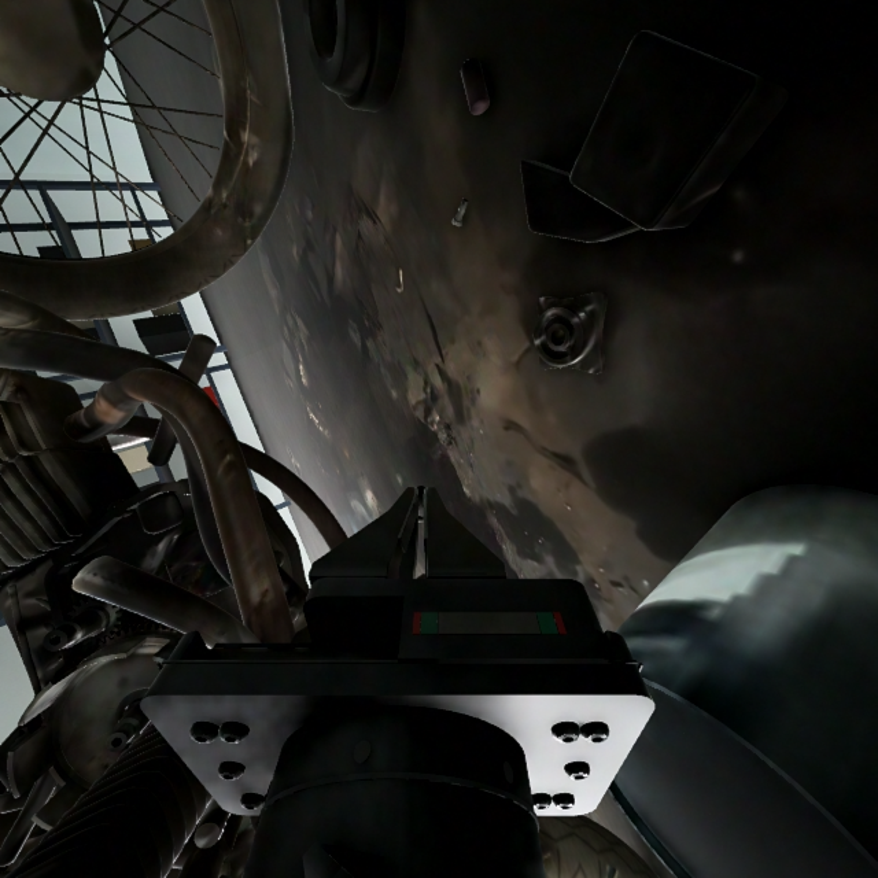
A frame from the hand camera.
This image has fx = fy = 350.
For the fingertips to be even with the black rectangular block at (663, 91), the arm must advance 57 mm.
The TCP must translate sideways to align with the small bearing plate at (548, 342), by 88 mm to the right.
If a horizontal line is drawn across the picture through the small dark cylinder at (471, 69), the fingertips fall below it.
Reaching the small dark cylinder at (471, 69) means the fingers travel 30 mm to the right, 209 mm up and 194 mm forward.
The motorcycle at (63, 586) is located 308 mm from the end effector's fingertips.
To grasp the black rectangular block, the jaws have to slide right.
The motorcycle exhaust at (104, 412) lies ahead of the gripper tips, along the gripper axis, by 112 mm.
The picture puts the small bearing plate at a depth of 258 mm.
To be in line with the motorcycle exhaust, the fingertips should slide 248 mm to the left.
